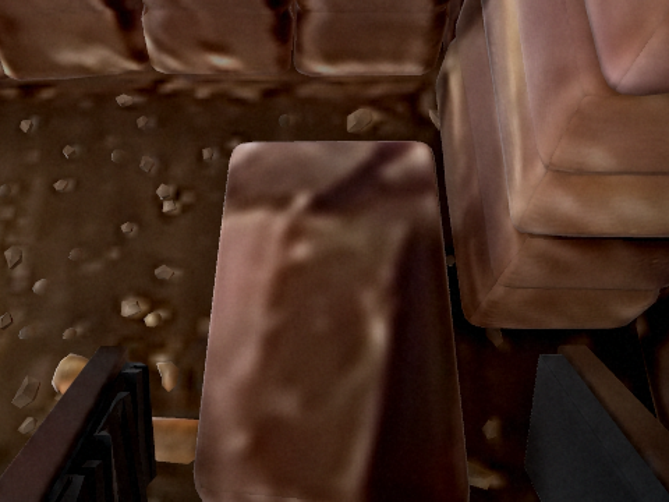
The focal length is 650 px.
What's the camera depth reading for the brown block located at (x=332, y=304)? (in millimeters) 92 mm
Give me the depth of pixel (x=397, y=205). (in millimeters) 98 mm
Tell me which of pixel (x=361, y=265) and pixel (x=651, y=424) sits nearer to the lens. Pixel (x=651, y=424)
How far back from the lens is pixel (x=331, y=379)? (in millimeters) 87 mm
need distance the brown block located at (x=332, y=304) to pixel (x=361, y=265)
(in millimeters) 7 mm
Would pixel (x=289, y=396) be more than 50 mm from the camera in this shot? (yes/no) Yes
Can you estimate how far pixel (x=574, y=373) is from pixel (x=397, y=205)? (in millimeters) 34 mm
